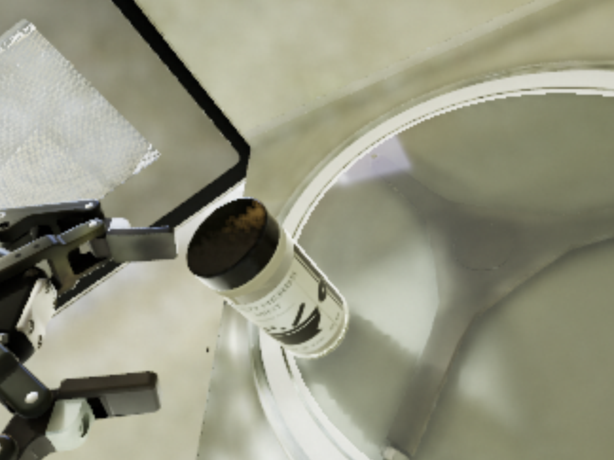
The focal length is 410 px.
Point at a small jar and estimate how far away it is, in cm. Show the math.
Position in the image: (296, 303)
Edges: (264, 330), (321, 271)
Span in the image = sqrt((321 - 264)**2 + (330 - 271)**2) = 82 px
Physical span ~ 4.1 cm
Depth = focal length * physical span / span in the image = 410 * 4.1 / 82 = 20.5 cm
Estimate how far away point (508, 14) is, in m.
0.299
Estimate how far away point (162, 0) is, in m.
0.309
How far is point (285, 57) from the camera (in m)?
0.335
